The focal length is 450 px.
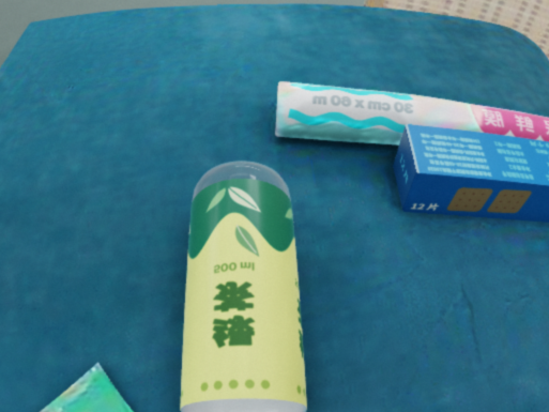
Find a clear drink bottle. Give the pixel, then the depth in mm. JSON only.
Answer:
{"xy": [260, 281], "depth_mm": 229}

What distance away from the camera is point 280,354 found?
210mm

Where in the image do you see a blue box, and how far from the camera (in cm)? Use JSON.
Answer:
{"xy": [507, 169], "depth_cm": 31.2}

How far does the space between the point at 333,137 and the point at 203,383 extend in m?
0.232

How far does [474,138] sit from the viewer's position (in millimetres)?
330

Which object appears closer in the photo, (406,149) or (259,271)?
(259,271)

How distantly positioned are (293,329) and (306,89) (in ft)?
0.670

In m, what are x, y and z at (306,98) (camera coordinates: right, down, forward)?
(0.026, -0.085, 0.350)

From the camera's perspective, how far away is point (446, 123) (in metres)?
0.351

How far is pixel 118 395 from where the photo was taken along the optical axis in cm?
24.5

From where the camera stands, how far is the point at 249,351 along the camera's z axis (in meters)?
0.205

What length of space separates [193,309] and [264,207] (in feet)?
0.238

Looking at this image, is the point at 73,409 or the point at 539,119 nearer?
the point at 73,409

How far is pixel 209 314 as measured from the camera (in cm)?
22.0

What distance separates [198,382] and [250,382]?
2.7cm

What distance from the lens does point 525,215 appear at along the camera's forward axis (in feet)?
1.109

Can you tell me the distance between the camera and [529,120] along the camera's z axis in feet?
1.163

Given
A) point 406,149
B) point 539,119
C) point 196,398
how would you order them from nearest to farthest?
point 196,398 → point 406,149 → point 539,119

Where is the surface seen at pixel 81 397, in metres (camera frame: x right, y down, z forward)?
(-0.119, 0.118, 0.241)
